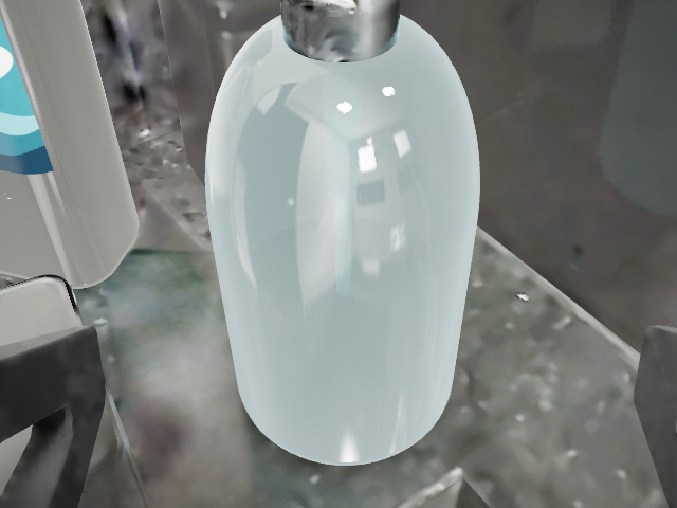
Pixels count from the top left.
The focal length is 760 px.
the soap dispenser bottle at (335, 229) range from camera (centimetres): 17.8
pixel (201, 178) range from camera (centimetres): 35.9
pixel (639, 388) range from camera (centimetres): 12.2
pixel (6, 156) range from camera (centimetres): 26.5
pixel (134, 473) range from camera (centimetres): 17.5
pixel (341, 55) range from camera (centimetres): 17.1
